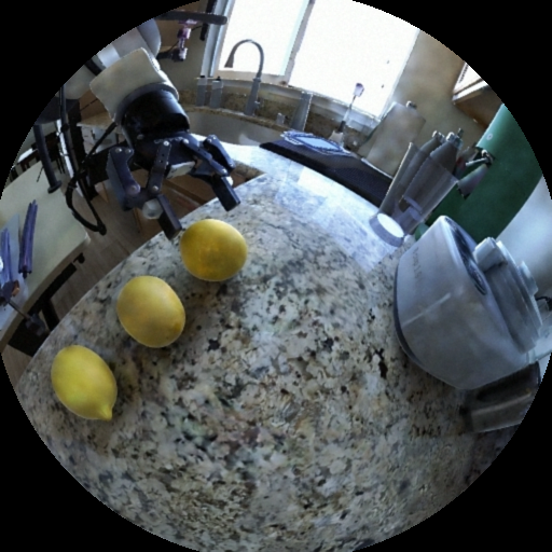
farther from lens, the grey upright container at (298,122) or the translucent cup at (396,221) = the grey upright container
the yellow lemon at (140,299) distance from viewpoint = 11.7 cm
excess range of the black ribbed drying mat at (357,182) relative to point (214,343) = 26.3 cm
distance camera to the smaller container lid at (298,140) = 51.2 cm
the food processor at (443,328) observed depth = 13.6 cm
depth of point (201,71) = 70.2 cm
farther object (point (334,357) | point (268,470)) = point (334,357)
